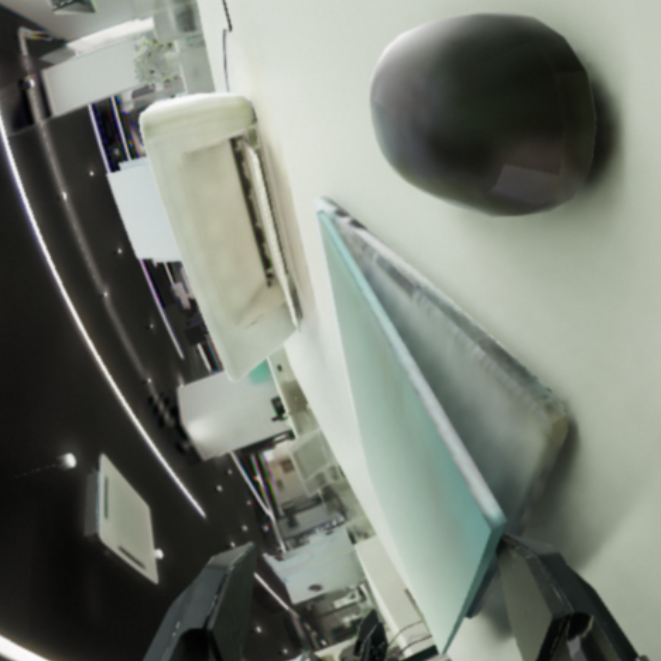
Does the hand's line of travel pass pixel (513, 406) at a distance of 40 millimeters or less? no
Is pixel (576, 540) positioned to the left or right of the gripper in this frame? Going by the photo, right.
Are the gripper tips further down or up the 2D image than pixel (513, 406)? The gripper tips are further down in the 2D image.
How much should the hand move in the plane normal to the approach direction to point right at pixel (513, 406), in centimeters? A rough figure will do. Move the gripper 5 centimeters to the right and 4 centimeters up.
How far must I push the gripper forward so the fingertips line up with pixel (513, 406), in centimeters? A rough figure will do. 3 centimeters in the pointing direction.
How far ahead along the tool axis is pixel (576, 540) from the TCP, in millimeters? Looks like 26 millimeters.
